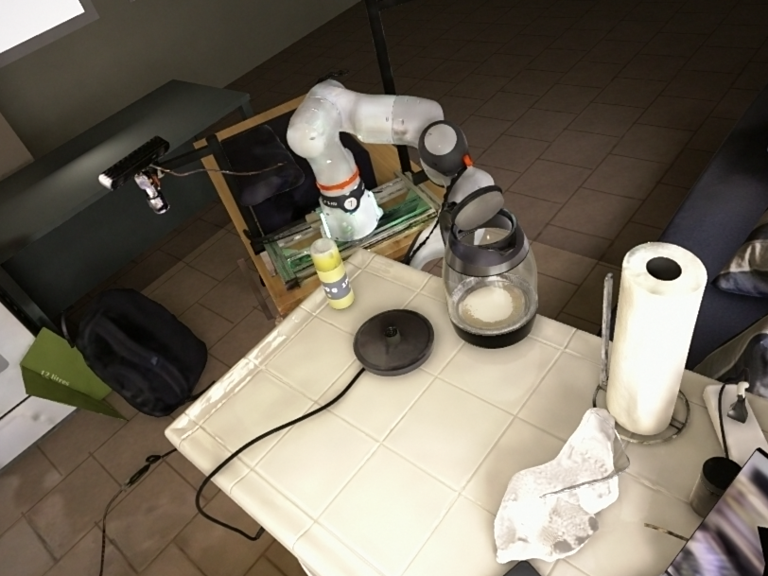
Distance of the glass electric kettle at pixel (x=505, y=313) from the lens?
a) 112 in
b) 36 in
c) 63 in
b) 36 in
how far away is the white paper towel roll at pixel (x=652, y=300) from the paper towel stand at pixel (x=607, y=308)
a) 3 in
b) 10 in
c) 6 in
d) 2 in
c) 6 in
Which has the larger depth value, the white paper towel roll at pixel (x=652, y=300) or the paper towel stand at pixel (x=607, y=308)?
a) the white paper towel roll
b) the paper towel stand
b) the paper towel stand
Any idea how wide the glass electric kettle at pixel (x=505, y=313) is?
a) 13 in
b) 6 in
b) 6 in
